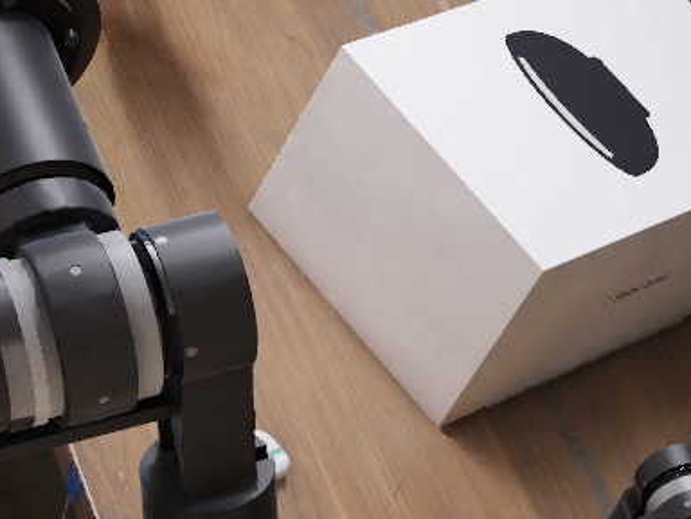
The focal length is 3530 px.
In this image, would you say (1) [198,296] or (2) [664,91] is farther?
(2) [664,91]

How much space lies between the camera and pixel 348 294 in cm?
292.6

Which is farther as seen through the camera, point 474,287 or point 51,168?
point 474,287

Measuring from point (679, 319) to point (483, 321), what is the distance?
1.137 ft

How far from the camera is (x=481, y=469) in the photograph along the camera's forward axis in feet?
9.465

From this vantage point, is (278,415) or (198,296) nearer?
(198,296)

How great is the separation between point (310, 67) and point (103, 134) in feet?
0.841

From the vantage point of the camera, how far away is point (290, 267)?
9.697 feet

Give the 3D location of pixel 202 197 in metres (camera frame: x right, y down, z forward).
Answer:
(-0.120, -0.052, 2.970)

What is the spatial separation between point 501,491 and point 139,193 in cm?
39.0

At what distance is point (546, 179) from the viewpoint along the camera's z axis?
2.848 m

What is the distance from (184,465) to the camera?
6.800 feet

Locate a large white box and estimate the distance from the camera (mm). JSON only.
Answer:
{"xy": [420, 172], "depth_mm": 2833}

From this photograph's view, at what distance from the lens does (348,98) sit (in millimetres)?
2866

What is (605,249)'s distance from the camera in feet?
9.288

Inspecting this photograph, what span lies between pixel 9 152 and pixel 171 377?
0.524 feet

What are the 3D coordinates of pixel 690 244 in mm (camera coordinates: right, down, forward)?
(290, -13, 2972)

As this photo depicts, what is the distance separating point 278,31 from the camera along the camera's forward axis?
3.166 meters
